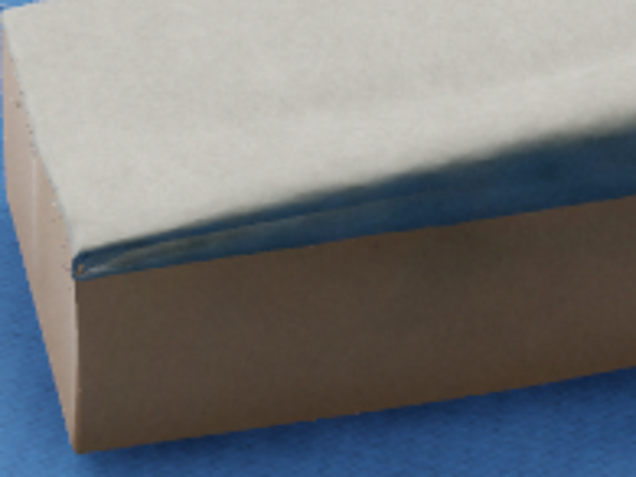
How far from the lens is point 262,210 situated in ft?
1.234

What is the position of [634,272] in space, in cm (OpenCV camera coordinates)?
(4.3, 0.5, 39.9)

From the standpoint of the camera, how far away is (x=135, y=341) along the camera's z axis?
15.05 inches

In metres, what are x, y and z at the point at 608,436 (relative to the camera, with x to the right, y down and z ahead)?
(0.040, 0.027, 0.398)

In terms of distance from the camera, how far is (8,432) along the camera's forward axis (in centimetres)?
39.4

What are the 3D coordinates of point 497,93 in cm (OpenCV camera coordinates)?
(2.4, -1.9, 39.2)

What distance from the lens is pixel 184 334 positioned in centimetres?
38.4

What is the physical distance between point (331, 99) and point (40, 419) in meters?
0.058

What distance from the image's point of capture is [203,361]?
387 mm

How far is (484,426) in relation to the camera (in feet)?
1.307

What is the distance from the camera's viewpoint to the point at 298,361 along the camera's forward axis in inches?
15.40

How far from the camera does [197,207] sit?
375mm

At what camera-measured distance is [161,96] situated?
396 millimetres
